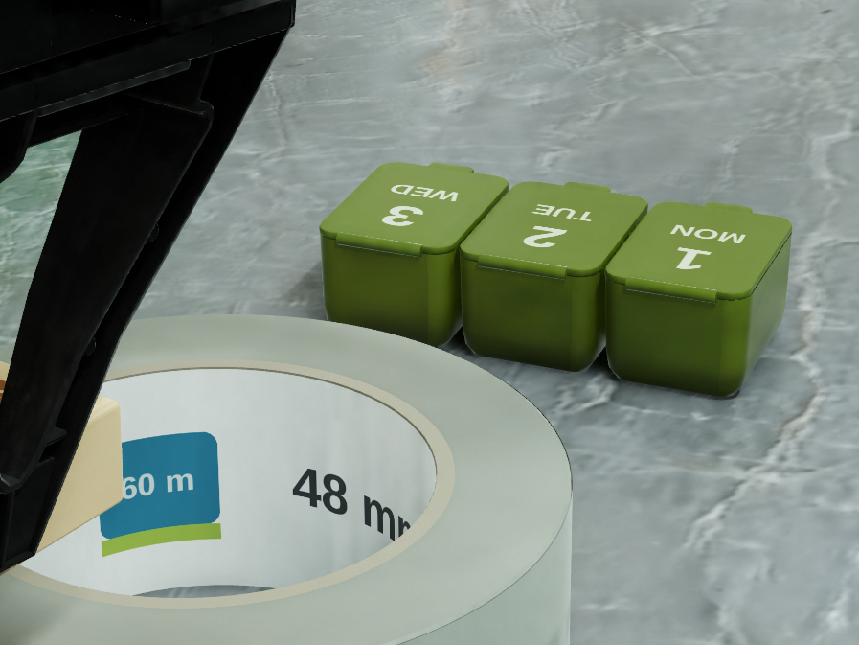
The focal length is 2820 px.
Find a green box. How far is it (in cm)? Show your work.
Pixel: (628, 281)
Opposite edges: (320, 232), (784, 310)
Size in the image = sqrt((784 - 320)^2 + (310 - 232)^2) = 471 px
Actual size ≈ 9.4 cm
Distance = focal length * actual size / size in the image = 2820 * 9.4 / 471 = 56.3 cm
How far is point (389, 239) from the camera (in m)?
0.56
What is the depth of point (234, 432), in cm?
47.7
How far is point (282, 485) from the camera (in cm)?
48.0
